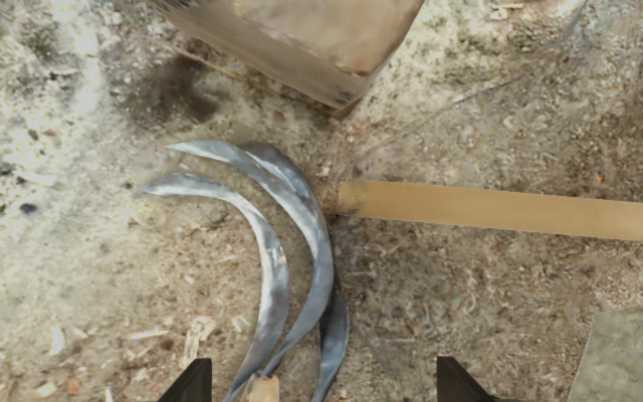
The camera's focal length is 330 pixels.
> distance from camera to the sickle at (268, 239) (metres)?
roughly 0.365 m
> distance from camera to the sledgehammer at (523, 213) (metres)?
roughly 0.330 m
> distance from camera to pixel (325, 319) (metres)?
roughly 0.369 m
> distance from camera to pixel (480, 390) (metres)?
roughly 0.101 m
